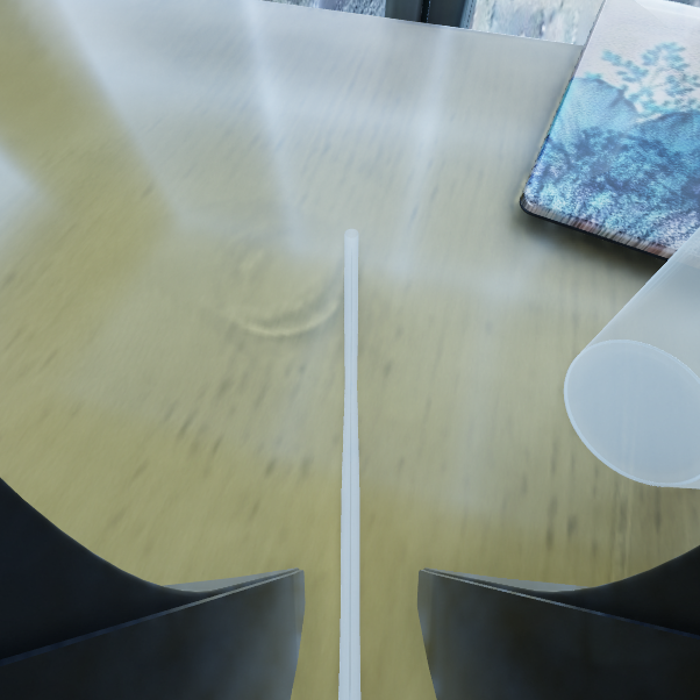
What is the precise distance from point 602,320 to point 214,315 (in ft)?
0.568

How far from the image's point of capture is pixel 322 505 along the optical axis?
0.130 metres

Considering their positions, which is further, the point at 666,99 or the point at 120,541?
the point at 666,99

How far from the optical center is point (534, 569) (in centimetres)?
12.1

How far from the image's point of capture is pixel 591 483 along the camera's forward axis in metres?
0.132

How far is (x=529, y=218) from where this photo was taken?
186mm

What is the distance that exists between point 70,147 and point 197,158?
0.248 ft

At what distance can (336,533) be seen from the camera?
0.413 feet

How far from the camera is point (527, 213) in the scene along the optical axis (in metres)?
0.180

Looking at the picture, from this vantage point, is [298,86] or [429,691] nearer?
[429,691]

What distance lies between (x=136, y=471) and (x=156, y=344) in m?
0.053

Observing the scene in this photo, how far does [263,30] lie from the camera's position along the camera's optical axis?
26.1 centimetres

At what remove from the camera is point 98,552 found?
4.89 inches

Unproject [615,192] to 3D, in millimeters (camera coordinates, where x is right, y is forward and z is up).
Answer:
(127, 173, 75)

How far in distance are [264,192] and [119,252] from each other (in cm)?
7.8

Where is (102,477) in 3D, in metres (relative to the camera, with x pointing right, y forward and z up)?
(-0.092, 0.135, -0.047)

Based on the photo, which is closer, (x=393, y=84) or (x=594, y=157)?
(x=594, y=157)

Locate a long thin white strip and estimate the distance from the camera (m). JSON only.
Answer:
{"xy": [351, 569], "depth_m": 0.116}
